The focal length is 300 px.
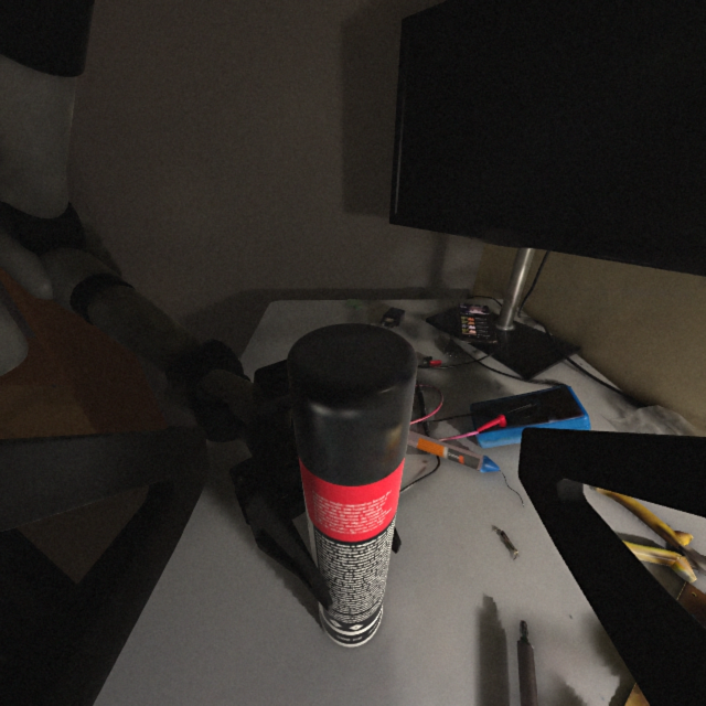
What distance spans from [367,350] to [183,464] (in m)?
0.073

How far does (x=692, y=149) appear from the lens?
0.322 meters

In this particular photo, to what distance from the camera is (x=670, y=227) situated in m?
0.355

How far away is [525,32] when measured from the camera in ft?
1.290

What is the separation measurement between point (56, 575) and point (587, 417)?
69.8 cm

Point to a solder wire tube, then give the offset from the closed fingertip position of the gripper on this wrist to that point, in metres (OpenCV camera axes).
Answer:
(457, 452), offset (0.124, 0.095, 0.286)

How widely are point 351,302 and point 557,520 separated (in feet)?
2.499

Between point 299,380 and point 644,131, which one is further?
point 644,131

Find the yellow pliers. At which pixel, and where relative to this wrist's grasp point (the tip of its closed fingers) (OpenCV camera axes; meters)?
(691,555), offset (0.310, 0.161, 0.199)

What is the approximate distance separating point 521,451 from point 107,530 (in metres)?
1.413

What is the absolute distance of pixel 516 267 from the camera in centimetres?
59.8

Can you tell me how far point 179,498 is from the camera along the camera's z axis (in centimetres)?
6.6

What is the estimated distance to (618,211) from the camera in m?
0.384

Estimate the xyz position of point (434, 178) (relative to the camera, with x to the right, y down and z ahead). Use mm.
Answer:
(150, -323, 556)

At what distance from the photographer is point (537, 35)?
38.5 centimetres

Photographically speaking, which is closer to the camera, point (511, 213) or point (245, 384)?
point (245, 384)

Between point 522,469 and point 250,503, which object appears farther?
point 250,503

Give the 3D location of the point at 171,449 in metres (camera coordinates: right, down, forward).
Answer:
(-0.038, 0.020, 0.063)

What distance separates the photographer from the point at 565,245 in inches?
17.27

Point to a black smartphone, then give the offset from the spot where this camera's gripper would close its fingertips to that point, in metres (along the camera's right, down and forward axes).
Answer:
(473, 322), offset (0.262, -0.093, 0.579)
